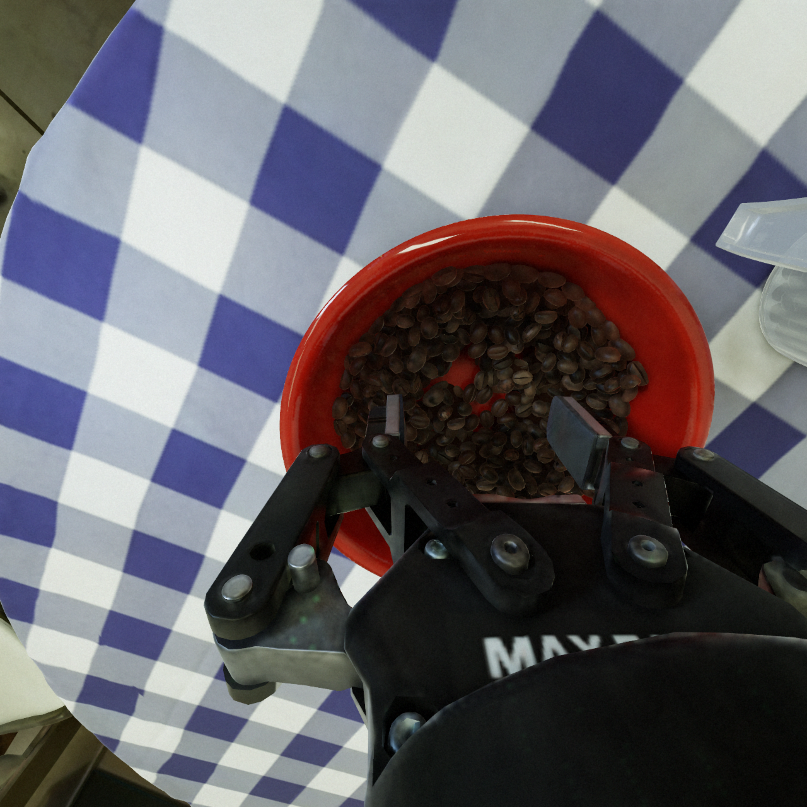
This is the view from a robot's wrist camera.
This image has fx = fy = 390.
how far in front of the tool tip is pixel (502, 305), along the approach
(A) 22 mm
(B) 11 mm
B
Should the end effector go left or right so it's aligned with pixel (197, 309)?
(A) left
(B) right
A
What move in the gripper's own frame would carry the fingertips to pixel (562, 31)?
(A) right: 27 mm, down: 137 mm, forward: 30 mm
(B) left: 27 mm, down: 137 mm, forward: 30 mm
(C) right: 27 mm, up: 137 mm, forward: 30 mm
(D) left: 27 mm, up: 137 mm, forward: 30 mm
C
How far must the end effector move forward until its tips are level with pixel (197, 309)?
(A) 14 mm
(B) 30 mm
B
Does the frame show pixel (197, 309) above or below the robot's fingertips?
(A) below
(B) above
B
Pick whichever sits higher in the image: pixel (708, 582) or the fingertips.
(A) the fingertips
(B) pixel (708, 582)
A
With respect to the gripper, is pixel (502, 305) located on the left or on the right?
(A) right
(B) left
A
